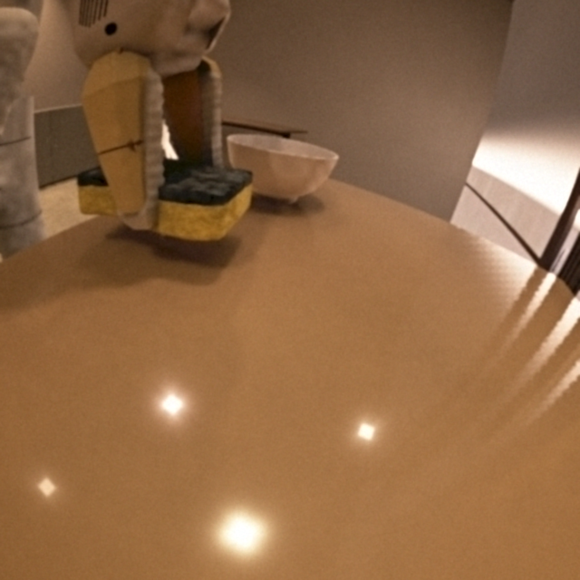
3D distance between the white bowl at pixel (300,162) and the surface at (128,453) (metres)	0.255
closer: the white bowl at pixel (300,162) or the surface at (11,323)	surface at (11,323)
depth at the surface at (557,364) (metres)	0.170
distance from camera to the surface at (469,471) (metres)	0.097
